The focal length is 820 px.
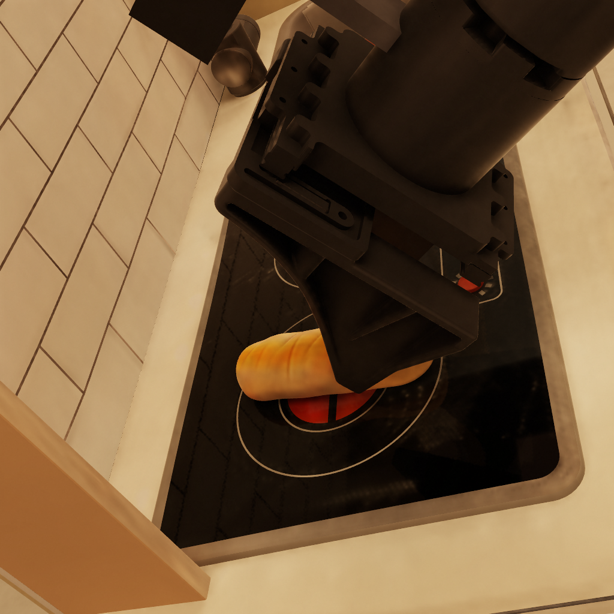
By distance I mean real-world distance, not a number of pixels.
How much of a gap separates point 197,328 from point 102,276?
62mm

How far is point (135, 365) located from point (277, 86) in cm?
24.9

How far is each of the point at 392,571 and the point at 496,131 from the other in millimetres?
167

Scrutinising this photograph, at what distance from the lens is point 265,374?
386 mm

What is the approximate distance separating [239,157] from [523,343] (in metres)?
0.164

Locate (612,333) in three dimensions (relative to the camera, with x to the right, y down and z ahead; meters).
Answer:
(0.128, 0.011, 0.342)

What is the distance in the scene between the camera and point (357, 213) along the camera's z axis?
0.901 ft

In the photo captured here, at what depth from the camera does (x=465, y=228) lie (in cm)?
26.9

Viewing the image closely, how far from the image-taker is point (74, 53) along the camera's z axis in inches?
19.95

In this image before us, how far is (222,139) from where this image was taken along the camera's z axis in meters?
0.647

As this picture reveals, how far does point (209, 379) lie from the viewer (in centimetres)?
43.5

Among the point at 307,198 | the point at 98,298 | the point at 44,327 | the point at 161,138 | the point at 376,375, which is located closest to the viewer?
the point at 307,198

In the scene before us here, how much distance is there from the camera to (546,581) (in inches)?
11.09

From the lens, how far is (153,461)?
16.40 inches

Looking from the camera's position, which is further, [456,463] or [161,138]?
[161,138]

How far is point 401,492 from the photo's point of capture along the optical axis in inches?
12.97

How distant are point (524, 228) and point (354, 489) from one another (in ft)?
0.520

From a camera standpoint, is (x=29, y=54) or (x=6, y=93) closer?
(x=6, y=93)

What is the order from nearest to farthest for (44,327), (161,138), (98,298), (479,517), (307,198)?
(307,198)
(479,517)
(44,327)
(98,298)
(161,138)

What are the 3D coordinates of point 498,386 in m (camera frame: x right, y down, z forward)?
(0.081, 0.033, 0.345)

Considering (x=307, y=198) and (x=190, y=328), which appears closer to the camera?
(x=307, y=198)

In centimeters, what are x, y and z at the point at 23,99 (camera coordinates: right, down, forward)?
(-15.4, -11.3, 44.6)

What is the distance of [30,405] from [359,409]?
0.154 meters
